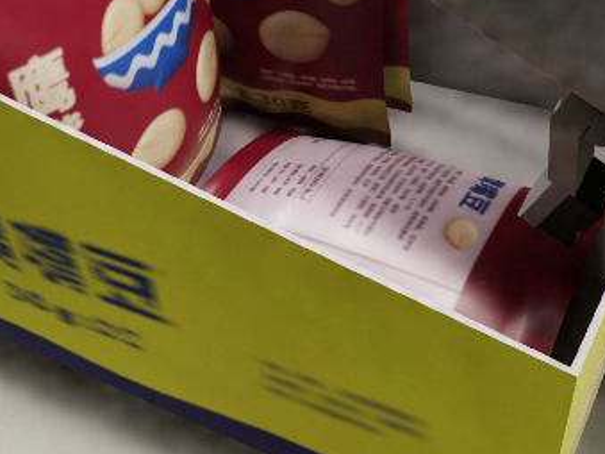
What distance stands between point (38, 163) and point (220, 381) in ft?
0.212

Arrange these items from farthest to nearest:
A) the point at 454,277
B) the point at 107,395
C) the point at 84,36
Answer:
the point at 107,395
the point at 454,277
the point at 84,36

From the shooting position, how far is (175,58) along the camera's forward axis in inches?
9.53

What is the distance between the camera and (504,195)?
0.852 ft

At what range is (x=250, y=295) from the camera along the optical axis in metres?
0.173

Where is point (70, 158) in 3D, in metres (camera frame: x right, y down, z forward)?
(-0.046, -0.014, 0.171)

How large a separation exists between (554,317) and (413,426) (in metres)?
0.066

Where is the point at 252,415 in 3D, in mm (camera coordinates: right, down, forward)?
(-12, 44, 205)

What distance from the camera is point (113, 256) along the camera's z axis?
0.188m

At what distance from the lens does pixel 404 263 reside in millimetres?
235

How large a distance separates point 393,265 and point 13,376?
0.137m

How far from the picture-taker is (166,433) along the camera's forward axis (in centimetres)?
26.6

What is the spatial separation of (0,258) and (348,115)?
128mm

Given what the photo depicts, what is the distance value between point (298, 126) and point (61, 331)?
12.2 centimetres

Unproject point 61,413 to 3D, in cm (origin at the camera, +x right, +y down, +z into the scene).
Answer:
(-7.6, 5.9, 27.5)

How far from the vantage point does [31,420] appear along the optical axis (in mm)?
273

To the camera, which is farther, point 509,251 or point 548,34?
point 509,251

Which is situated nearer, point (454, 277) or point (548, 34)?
point (548, 34)

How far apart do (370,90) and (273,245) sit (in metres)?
0.134

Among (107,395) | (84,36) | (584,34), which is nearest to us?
(584,34)

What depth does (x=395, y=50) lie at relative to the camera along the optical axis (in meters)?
0.296

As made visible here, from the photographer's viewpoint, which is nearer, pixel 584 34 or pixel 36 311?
pixel 584 34

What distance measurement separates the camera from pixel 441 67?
31.5 centimetres
